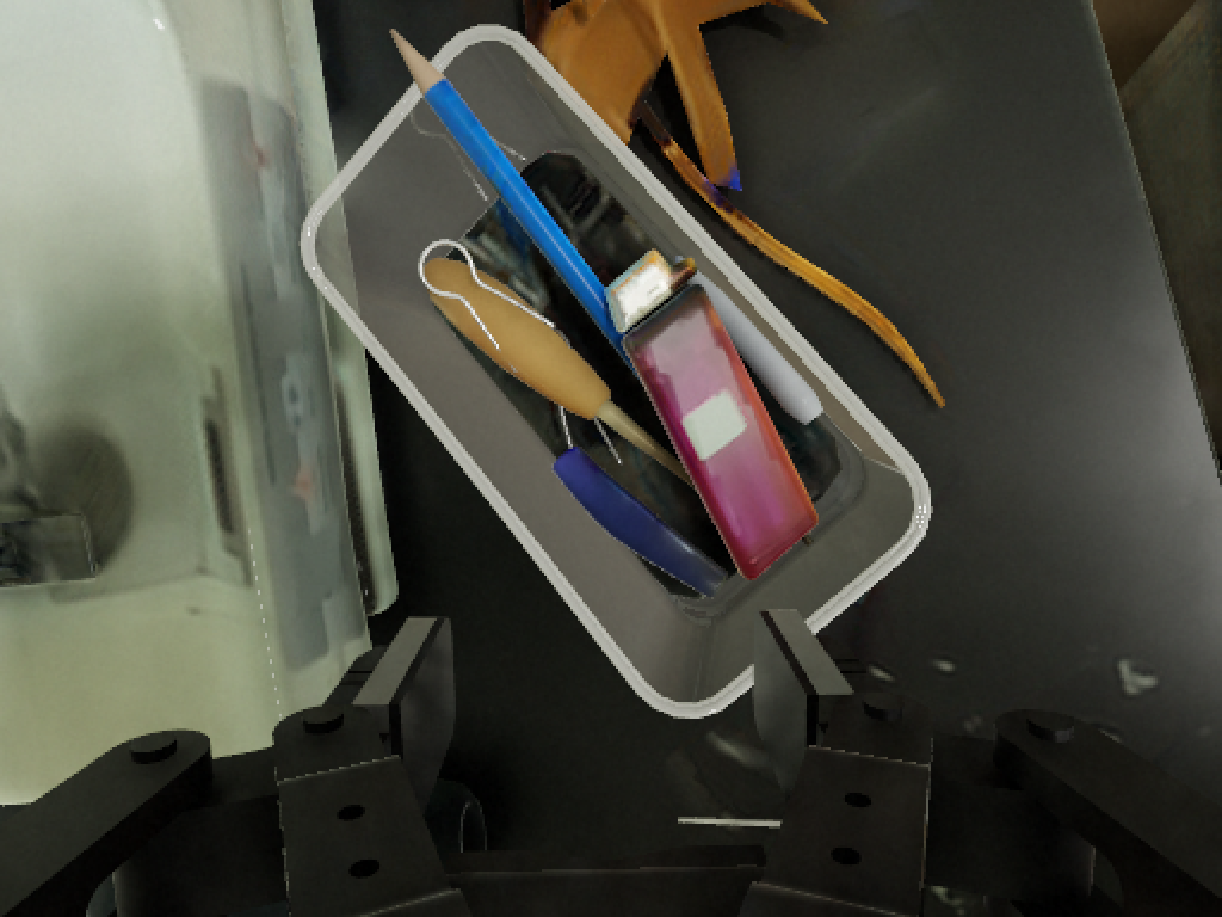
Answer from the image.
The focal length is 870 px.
In the real world, how long is the blue pen cap @ (628, 509) in metres? 0.055 m
Set the gripper width for the blue pen cap @ (628, 509): how wide is it in metres? 0.012 m
distance camera the blue pencil @ (452, 108)
[metres] 0.201 m
Could you estimate how far the blue pen cap @ (628, 509) is from the camera in metres? 0.229 m
